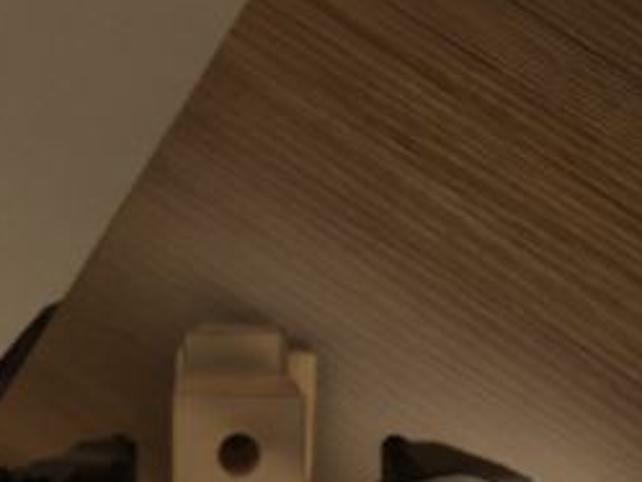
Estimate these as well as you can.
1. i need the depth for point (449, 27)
32.4 cm
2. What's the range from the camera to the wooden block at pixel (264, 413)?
21.5 cm
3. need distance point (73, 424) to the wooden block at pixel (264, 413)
11.8 cm
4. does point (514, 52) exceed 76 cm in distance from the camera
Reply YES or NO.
NO
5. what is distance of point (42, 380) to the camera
30.6 cm
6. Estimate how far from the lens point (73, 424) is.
30.7 cm
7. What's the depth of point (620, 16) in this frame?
33.0 cm
